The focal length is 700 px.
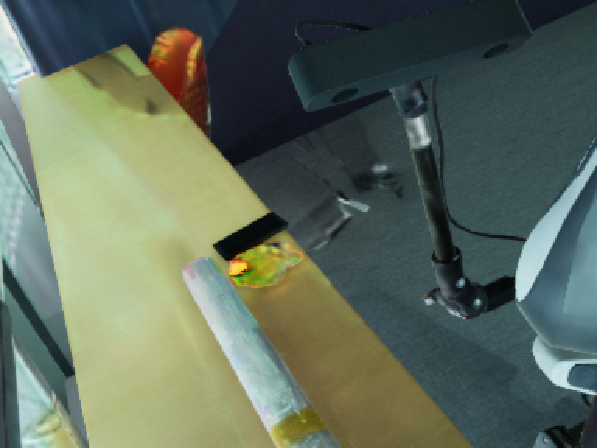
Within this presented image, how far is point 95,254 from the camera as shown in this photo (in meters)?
1.514

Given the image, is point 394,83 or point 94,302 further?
point 94,302

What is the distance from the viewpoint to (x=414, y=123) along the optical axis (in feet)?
1.727

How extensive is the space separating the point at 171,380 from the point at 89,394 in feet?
0.481

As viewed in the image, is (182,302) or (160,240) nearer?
(182,302)

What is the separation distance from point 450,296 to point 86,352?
0.820 m

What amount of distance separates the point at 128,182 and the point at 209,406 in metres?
0.853

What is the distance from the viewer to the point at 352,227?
2.567m

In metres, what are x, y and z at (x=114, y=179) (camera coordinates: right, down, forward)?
(-0.475, -0.114, 1.797)

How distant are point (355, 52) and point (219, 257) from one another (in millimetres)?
948

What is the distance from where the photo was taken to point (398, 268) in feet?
7.574

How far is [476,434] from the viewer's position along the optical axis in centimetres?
171.6

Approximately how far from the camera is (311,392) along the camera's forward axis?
40.28 inches

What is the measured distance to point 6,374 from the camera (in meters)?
0.920

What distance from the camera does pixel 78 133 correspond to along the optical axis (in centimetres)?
213.9

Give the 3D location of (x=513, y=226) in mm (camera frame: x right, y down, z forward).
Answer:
(709, 8, 2326)

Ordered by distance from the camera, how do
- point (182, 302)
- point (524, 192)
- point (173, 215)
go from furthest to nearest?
point (524, 192), point (173, 215), point (182, 302)
